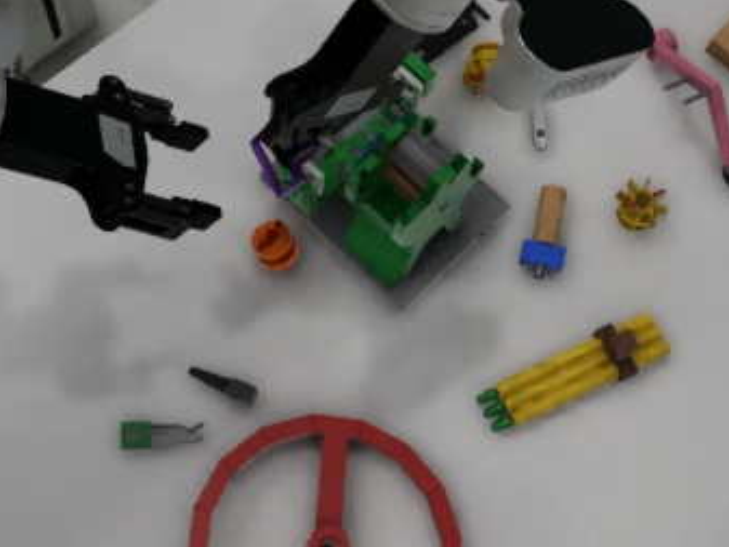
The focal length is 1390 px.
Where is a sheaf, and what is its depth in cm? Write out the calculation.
Pixel: (630, 351)
Opposite edges: (506, 407), (659, 330)
Size in the image = √((659 - 506)² + (407 - 330)²) = 171 px
Real size ≈ 12.1 cm
Depth = focal length × real size / size in the image = 1390 × 12.1 / 171 = 98.4 cm
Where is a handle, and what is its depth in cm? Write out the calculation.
Pixel: (548, 228)
Opposite edges: (538, 278), (554, 186)
Size in the image = √((554 - 538)² + (278 - 186)²) = 93 px
Real size ≈ 6.7 cm
Depth = focal length × real size / size in the image = 1390 × 6.7 / 93 = 100.1 cm
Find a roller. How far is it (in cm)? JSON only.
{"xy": [420, 154], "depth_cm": 85.7}
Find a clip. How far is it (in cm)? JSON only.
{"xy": [128, 444], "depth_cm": 91.8}
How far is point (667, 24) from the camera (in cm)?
106.4
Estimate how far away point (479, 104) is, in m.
1.032
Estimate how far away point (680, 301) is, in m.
0.977
